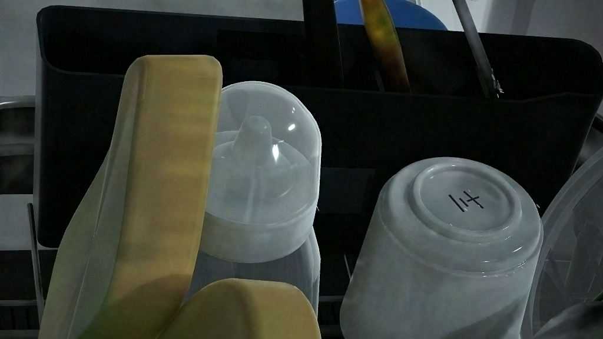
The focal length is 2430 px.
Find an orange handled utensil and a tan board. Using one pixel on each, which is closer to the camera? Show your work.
Orange handled utensil: at (380, 19), depth ≈ 114.2 cm
Tan board: at (117, 256), depth ≈ 97.9 cm
Comparison: 97.9 < 114.2
Closer: tan board
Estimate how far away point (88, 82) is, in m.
1.098
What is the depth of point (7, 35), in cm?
140.6
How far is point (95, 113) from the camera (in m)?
1.113
